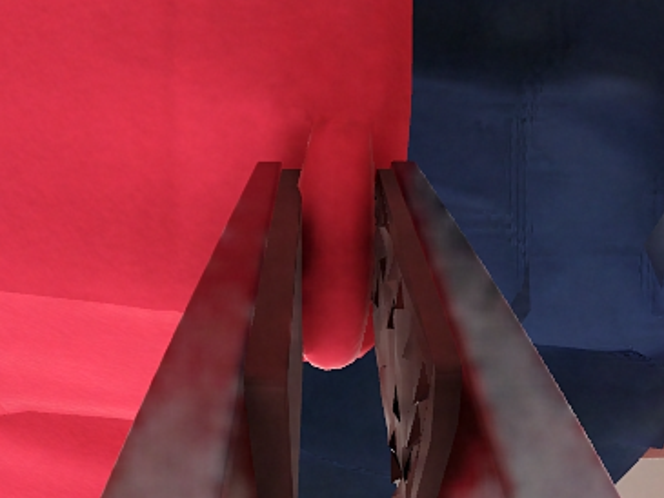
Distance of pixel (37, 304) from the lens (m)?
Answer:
I'd estimate 0.101 m.
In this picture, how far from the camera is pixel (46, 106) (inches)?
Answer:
Roughly 3.3 in from the viewpoint.
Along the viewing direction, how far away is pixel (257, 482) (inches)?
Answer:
Close to 1.6 in.
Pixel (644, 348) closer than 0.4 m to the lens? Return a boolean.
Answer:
true
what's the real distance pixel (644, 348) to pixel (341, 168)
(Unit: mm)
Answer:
Around 213 mm, point to point.
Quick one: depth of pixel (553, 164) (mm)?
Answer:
It's 161 mm away.
